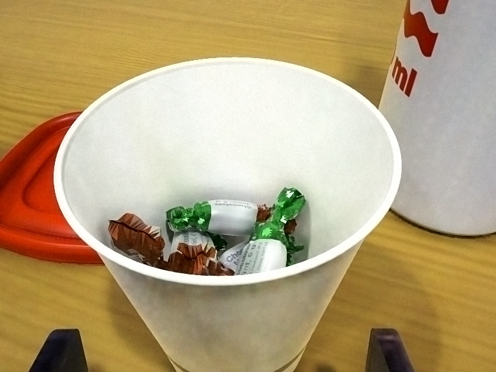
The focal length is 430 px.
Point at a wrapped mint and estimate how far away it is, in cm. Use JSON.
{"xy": [221, 213], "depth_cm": 15.7}
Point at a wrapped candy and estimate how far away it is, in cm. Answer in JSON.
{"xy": [267, 234], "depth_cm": 15.2}
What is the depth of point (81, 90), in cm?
32.5
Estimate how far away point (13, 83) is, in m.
0.332
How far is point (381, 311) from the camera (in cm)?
19.6
